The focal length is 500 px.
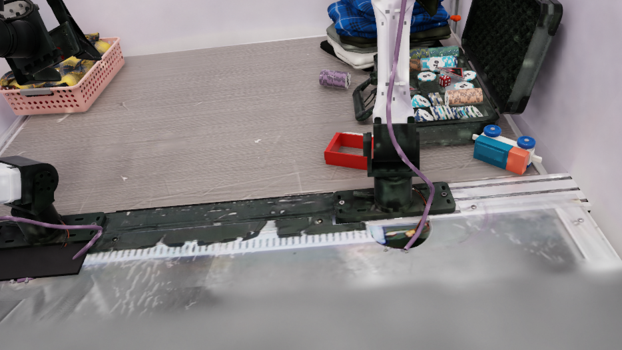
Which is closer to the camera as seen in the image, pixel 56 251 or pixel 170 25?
pixel 56 251

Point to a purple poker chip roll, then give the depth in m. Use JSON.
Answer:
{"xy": [332, 81], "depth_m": 1.183}

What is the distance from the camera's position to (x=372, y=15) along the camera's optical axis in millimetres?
1168

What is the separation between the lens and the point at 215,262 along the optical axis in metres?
0.79

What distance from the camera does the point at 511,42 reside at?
3.092 feet

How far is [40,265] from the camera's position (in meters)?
0.81

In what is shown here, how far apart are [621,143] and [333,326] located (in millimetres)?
486

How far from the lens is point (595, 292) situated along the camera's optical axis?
678 millimetres

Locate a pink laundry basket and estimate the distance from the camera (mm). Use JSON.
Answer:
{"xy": [71, 107], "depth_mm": 1218}

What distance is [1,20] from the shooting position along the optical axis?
721 millimetres

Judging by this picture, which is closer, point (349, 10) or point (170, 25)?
point (349, 10)

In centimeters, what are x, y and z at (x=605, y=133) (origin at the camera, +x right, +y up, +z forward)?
(44.5, 6.2, 75.5)

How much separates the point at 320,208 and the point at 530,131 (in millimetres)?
486

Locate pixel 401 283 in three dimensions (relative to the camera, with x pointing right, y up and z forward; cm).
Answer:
(13.1, -15.7, 72.0)

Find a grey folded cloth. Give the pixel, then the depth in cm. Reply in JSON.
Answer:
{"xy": [333, 31], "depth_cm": 132.1}

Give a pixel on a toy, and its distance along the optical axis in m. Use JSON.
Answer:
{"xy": [506, 149], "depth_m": 0.879}

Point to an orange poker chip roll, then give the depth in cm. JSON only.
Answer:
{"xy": [467, 94], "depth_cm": 99.5}

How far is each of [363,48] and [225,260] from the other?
26.86 inches

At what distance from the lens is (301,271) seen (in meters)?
0.76

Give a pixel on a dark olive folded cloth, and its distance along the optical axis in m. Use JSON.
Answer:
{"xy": [420, 36], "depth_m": 1.206}

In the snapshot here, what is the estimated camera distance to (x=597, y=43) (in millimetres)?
757

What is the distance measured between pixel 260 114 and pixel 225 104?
10.7 cm

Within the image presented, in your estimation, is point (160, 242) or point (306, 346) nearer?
point (306, 346)
